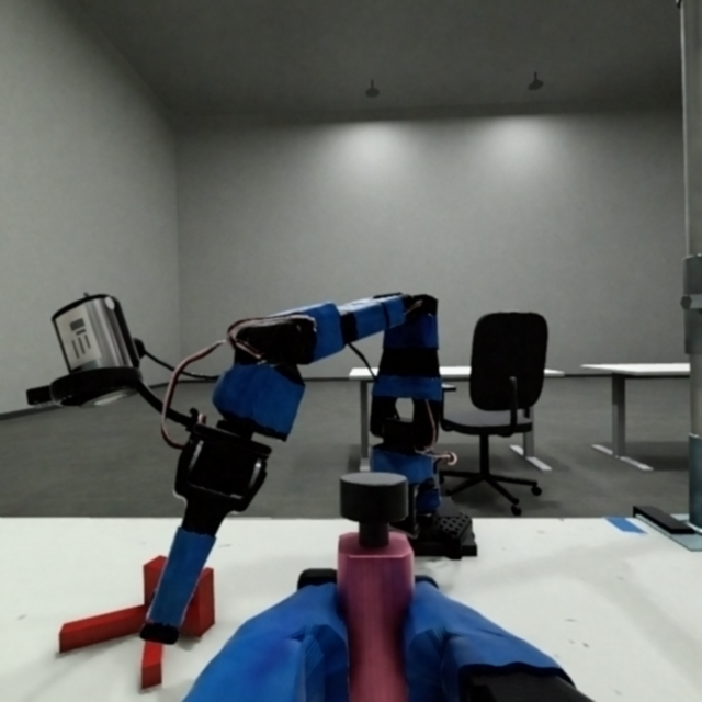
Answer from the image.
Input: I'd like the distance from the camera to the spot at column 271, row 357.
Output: About 248 millimeters.
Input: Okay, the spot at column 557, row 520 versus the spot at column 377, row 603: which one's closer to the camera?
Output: The closer one is the spot at column 377, row 603.
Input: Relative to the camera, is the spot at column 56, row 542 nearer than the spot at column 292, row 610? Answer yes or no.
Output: No.
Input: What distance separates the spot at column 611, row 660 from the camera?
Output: Its depth is about 255 millimeters.
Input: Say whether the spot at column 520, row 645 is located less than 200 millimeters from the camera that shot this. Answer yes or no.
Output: Yes.
